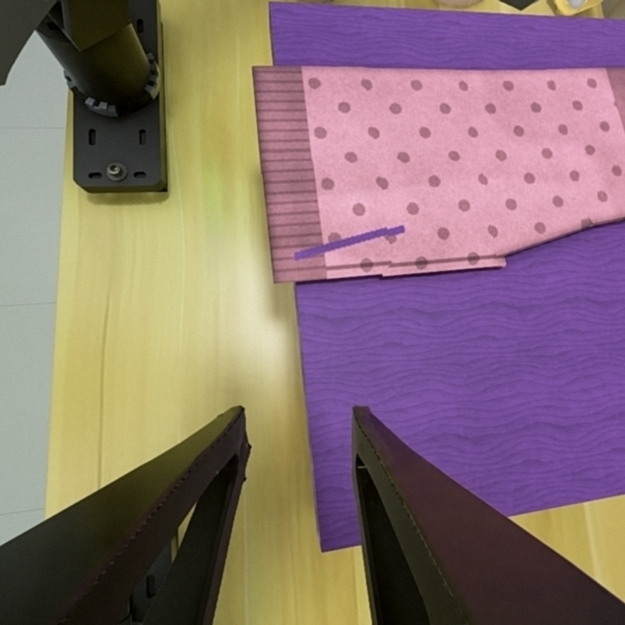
(1) To center the gripper on the short trousers at x=462, y=176, go left or right?
Solution: Right
(2) To center the surface at x=622, y=439 on the gripper's axis, what sideways and vertical motion is required, in centimetres?
Solution: Right: 20.9 centimetres, then down: 8.2 centimetres
(3) need the TCP aimed at the short trousers at x=462, y=176, camera frame up or down?
Solution: Up
(4) how much do we translate the arm in the plane perpendicular to the gripper's axis to target the surface at x=76, y=50
I need it in centimetres.
Solution: Left: 15.9 centimetres, then up: 16.4 centimetres
(5) What distance is the surface at x=423, y=331 from the robot's fingertips, in centimetres?
Solution: 12.6 centimetres
(6) Please report the distance between the lens and the short trousers at x=462, y=176. I need it in centimetres.
Solution: 20.1 centimetres
